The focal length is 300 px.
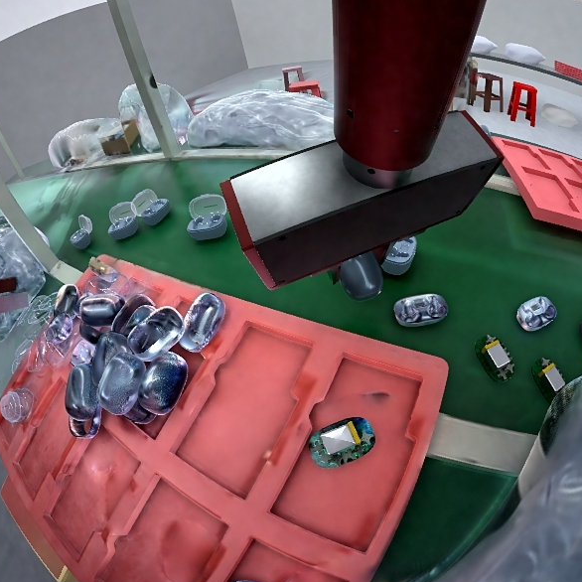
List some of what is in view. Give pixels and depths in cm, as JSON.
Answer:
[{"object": "circuit board", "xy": [503, 363], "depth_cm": 23.2}]

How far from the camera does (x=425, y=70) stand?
0.062 metres

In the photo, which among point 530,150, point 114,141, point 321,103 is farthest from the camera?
point 114,141

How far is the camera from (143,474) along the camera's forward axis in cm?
21.4

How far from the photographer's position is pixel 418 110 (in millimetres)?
79

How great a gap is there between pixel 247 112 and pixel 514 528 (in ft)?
2.590

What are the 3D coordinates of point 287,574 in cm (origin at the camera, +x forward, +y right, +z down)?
(15.6, -0.2, 21.8)

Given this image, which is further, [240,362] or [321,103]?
[321,103]

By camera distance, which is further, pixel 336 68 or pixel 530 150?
pixel 530 150

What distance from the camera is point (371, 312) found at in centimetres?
31.6

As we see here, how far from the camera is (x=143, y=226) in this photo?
0.529m

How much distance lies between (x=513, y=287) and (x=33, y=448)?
25.39 inches

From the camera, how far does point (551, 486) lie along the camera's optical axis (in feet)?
0.336

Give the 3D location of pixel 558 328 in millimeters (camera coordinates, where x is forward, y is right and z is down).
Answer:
(247, 310, 45)

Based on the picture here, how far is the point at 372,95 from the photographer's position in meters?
0.078

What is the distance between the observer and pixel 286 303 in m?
0.345

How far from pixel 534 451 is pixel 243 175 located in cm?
26.8

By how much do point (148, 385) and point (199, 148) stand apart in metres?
0.691
